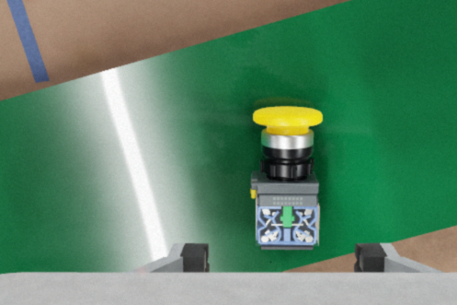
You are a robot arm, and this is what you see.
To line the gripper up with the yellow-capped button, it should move one centimetre right and two centimetres up.
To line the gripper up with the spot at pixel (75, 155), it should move twelve centimetres left and three centimetres up.
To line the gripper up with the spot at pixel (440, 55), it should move ten centimetres right and nine centimetres up.
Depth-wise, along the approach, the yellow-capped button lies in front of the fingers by six centimetres.
